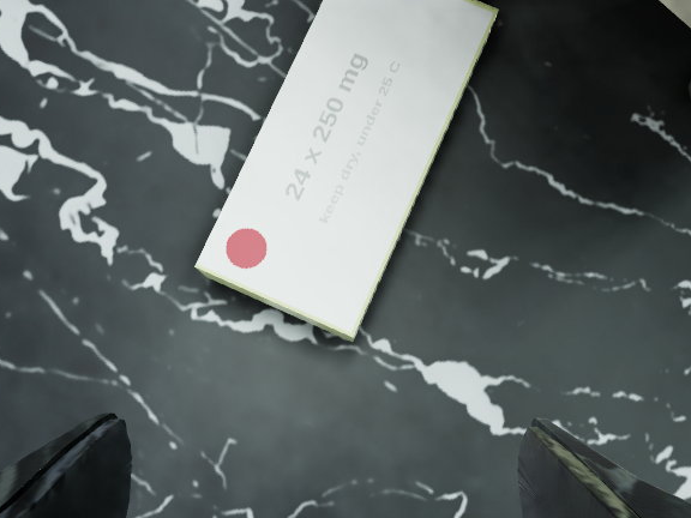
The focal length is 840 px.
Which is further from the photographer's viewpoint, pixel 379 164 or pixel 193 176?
pixel 193 176

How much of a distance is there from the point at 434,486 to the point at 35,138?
161 mm

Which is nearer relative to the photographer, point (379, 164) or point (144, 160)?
point (379, 164)

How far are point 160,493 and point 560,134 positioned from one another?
0.529ft

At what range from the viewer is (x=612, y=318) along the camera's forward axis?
0.817 ft

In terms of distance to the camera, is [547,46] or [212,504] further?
[547,46]

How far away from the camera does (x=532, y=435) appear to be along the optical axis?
140 mm

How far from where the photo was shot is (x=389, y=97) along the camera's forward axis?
23.9cm

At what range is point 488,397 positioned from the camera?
245mm

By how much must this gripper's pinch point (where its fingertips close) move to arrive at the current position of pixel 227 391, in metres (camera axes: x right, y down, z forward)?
(-0.030, 0.014, 0.103)

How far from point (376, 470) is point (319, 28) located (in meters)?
0.130

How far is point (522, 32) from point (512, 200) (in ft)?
0.180

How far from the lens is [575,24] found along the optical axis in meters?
0.265

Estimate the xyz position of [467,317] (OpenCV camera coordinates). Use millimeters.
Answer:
(36, 17, 249)

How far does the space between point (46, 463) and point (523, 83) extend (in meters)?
0.195

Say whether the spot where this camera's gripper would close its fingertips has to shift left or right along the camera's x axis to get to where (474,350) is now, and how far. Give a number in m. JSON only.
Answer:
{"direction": "right", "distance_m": 0.043}

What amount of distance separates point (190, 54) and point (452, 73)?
0.276ft

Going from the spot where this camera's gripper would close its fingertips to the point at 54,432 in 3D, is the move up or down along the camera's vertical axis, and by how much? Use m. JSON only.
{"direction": "down", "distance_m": 0.025}

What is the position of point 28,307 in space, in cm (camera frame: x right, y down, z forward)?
(-9.5, 1.5, 25.1)

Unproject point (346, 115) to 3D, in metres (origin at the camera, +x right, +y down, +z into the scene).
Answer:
(0.000, -0.041, 0.239)

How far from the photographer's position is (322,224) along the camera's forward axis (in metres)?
0.233

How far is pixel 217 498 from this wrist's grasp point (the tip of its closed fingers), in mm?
112

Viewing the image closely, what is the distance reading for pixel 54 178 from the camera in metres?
0.257

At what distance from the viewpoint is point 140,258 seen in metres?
0.253

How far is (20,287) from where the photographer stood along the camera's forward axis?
0.252 m
